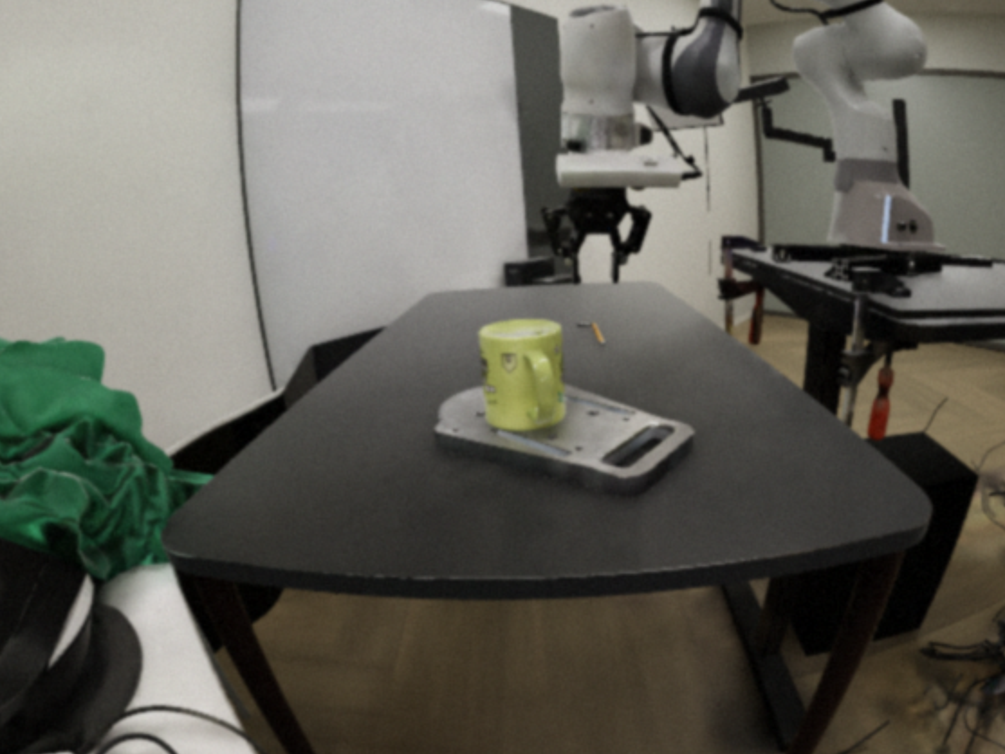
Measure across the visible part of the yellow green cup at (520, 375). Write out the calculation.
Physical size ≈ 8.1 cm
Opposite edges: (481, 377), (562, 373)
Apparent size = √((562 - 481)² + (377 - 373)²) = 81 px
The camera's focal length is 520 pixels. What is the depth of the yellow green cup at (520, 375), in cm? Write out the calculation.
Distance from the camera = focal length × physical size / apparent size = 520 × 8.1 / 81 = 52.0 cm
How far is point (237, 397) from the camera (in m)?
1.418
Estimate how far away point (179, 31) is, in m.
1.054
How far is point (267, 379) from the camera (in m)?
1.485
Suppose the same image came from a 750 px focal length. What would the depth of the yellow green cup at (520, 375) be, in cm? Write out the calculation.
Distance from the camera = focal length × physical size / apparent size = 750 × 8.1 / 81 = 75.0 cm
